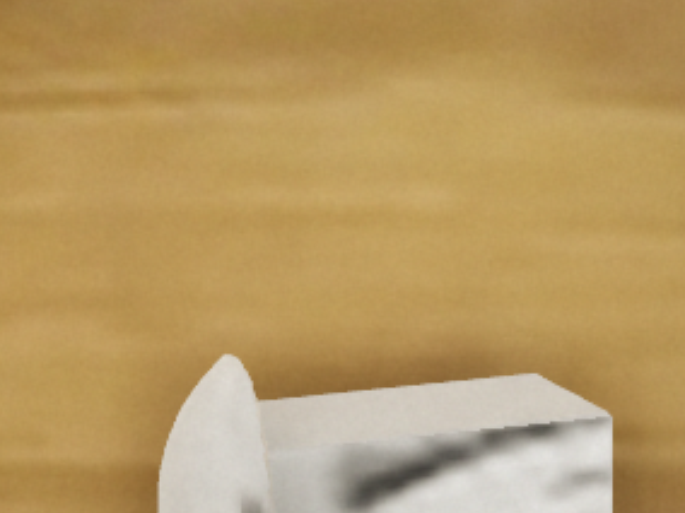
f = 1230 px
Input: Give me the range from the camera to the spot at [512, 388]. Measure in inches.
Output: 3.4 in
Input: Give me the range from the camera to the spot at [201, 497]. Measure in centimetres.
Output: 7.4 cm
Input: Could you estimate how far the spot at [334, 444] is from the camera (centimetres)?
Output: 7.5 cm
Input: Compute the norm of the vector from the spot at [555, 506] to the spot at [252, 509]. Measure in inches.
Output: 0.8 in
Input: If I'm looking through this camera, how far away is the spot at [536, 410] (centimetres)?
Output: 8.1 cm
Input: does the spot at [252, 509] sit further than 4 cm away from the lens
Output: Yes
